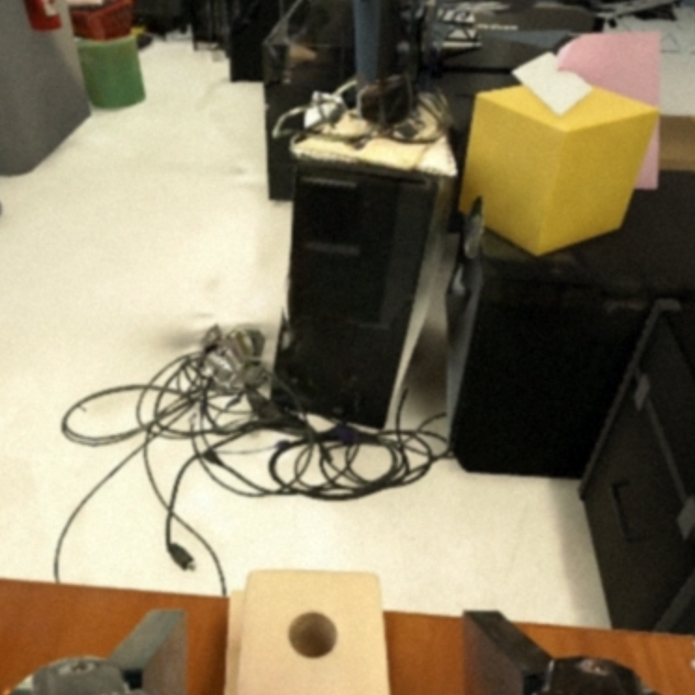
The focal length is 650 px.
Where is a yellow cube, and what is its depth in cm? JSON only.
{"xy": [572, 139], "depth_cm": 89.2}
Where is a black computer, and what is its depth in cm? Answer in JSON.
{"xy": [410, 174], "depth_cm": 97.0}
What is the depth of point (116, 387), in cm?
138.4
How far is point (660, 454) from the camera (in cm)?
86.8
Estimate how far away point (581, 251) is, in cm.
101.4
